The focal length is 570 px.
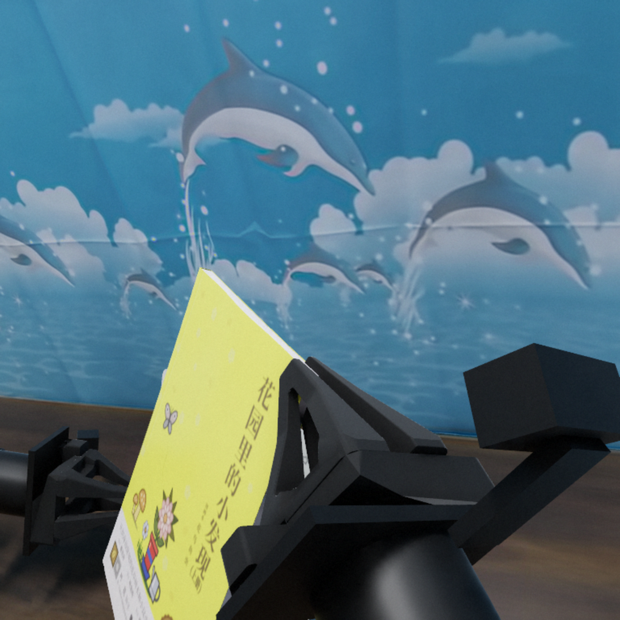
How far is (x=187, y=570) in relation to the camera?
322 mm

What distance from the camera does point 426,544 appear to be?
0.610ft

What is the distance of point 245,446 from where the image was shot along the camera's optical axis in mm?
296

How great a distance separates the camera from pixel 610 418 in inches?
6.23

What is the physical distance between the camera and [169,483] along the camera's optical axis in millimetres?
366

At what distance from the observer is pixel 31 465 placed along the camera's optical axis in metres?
0.515

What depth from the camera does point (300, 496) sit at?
211 mm

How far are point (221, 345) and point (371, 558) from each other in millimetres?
182

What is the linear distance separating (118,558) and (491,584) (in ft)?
0.977

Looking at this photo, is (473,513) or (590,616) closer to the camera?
(473,513)

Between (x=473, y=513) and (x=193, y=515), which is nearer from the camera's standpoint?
(x=473, y=513)

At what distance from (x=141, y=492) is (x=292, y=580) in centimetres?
25.0

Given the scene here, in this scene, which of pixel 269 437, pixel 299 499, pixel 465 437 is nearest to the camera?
pixel 299 499

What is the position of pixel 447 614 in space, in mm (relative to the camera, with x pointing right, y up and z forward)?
(41, -90, 170)

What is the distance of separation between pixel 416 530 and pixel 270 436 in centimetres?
10.5

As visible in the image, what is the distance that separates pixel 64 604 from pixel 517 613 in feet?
1.349

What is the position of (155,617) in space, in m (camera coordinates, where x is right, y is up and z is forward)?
(-0.092, -0.184, 0.343)

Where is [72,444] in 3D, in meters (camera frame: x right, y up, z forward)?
(-0.232, -0.131, 0.561)

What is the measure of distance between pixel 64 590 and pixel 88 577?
0.077 ft

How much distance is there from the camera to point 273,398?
0.926ft

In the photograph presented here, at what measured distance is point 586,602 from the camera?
445 millimetres

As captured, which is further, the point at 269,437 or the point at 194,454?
the point at 194,454

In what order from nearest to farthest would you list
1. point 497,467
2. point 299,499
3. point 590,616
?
point 299,499 → point 590,616 → point 497,467
